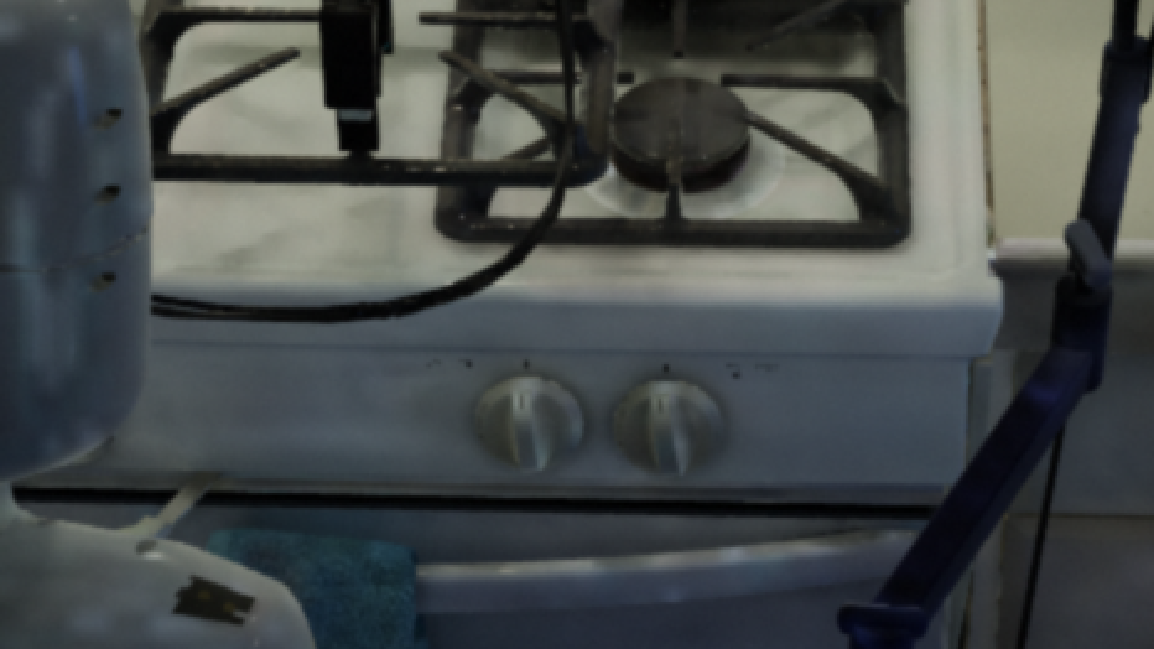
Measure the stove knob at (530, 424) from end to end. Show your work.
Physical size ≈ 5.8 cm
Endpoints: (475, 424), (581, 424)
Size in the image = 581 - 475 = 106 px
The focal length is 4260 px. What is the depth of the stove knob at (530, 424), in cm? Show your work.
Depth = focal length · physical size / size in the image = 4260 · 5.8 / 106 = 233.1 cm
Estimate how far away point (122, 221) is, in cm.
160.9
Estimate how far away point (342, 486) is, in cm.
234.7
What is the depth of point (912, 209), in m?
2.338
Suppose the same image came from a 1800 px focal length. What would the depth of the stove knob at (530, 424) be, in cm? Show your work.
Depth = focal length · physical size / size in the image = 1800 · 5.8 / 106 = 98.5 cm
